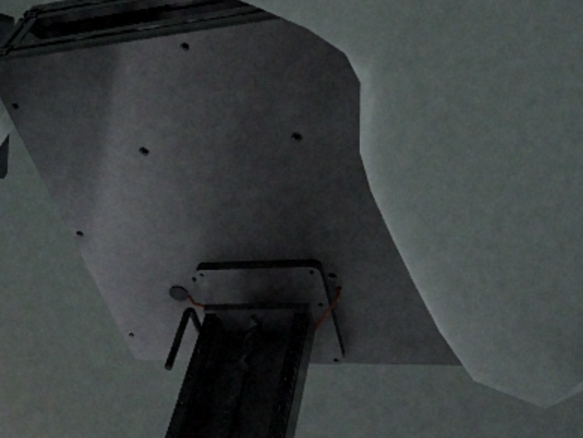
**Report the point-to-point distance between point (228, 387) and point (72, 90). (in centimetres) Answer in a sentence.**
They're about 40 centimeters apart.

**depth of point (334, 59)
(in centimetres) Tell me briefly.**
About 83 centimeters.

**Depth of point (192, 123) from the viewer (centimetres)? Tell me briefly.**
91 centimeters from the camera.

